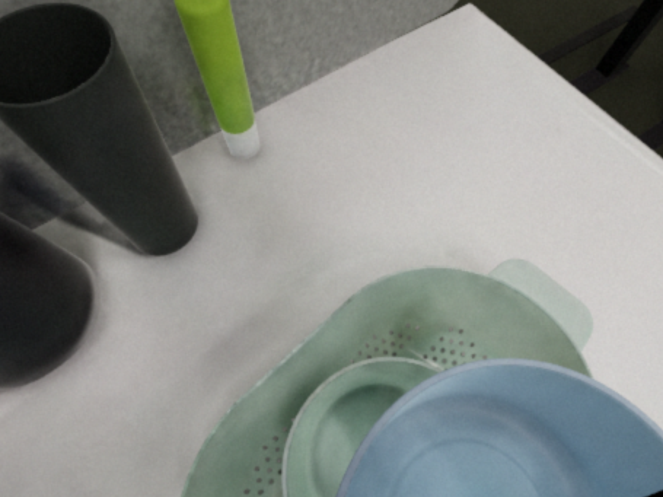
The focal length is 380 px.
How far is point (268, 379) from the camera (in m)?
0.226
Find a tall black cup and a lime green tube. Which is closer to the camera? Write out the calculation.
Tall black cup: at (89, 124), depth ≈ 20.7 cm
Lime green tube: at (222, 76), depth ≈ 30.3 cm
Compare the depths: 20.7 < 30.3
Closer: tall black cup
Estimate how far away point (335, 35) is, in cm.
41.3
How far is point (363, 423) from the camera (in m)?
0.295
